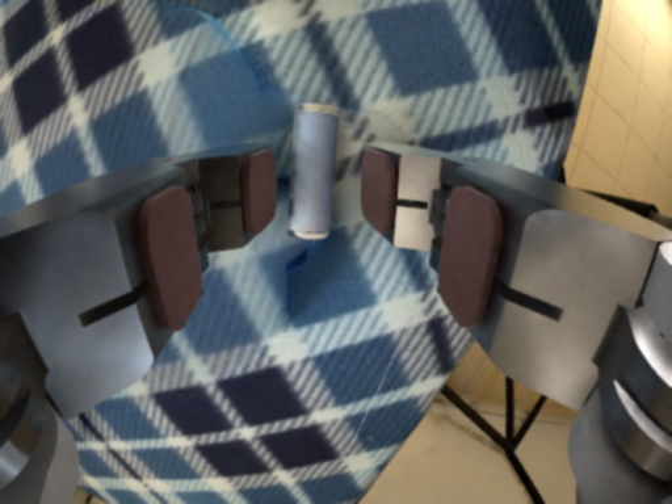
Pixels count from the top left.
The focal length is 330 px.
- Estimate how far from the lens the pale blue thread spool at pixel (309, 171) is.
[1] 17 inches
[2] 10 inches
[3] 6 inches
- 3
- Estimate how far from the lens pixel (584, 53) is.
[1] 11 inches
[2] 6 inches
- 2
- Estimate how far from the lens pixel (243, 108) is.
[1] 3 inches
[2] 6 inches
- 2
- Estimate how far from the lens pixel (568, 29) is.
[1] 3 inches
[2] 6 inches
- 2
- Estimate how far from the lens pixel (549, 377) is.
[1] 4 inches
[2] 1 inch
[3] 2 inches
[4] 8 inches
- 3
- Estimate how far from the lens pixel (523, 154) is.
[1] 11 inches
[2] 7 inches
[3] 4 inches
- 2
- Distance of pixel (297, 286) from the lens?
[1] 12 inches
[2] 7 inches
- 2
